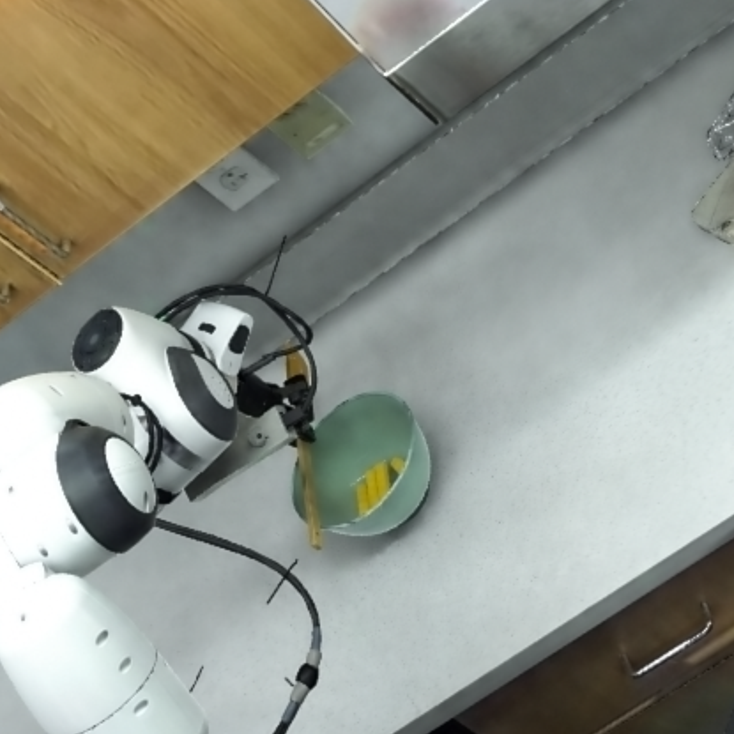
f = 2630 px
The depth of the point at x=616, y=706 is 2.75 meters.
In camera coordinates, the wooden spoon near x=310, y=501 has a depth of 2.73 meters.
Measured from the camera, the pale green bowl near x=377, y=416 is 2.86 meters away.
Given the point at x=593, y=214 and the point at x=85, y=699, the farther one from the lens is the point at x=593, y=214.
